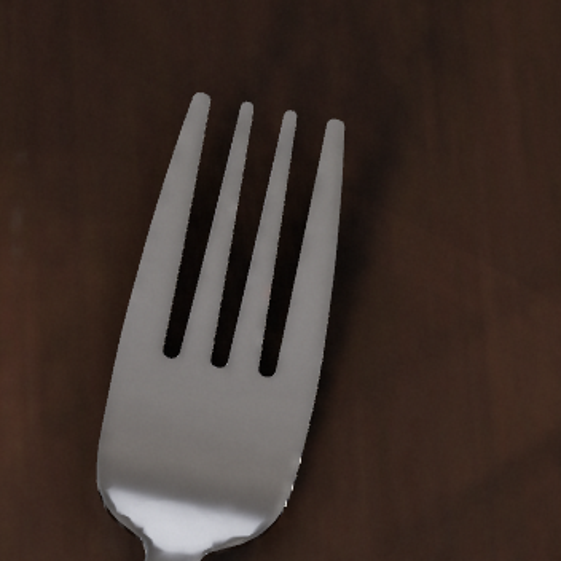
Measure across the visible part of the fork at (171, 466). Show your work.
Actual span ≈ 2.7 cm
Edge pixels: (97, 452), (291, 491)
Span in pixels = √((291 − 97)² + (491 − 452)²) = 198 px
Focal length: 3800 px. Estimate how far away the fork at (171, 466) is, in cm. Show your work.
Distance = focal length × actual span ÷ span in pixels = 3800 × 2.7 ÷ 198 = 51.8 cm
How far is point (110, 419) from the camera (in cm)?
51.8
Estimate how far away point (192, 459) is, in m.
0.517
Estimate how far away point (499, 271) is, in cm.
53.7
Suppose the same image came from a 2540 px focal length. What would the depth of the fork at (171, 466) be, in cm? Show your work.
Distance = focal length × actual span ÷ span in pixels = 2540 × 2.7 ÷ 198 = 34.6 cm
